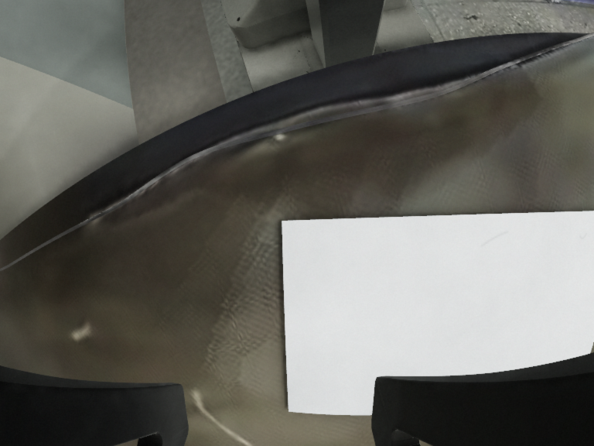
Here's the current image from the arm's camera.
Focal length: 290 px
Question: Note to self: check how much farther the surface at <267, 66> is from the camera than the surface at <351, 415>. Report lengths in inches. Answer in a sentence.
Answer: The front-to-back separation from the surface at <351, 415> back to the surface at <267, 66> is 22 inches.

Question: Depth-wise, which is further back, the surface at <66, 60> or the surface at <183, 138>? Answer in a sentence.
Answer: Of the surface at <66, 60> and the surface at <183, 138>, the more remote from the camera is the surface at <66, 60>.

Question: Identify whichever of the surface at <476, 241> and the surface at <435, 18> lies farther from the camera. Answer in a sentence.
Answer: As for the surface at <476, 241> and the surface at <435, 18>, the farther away is the surface at <435, 18>.

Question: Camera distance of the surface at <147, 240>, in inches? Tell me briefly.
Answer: The depth of the surface at <147, 240> is 4 inches.

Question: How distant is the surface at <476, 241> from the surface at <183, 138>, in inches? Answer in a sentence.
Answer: The vector from the surface at <183, 138> to the surface at <476, 241> has a length of 5 inches.

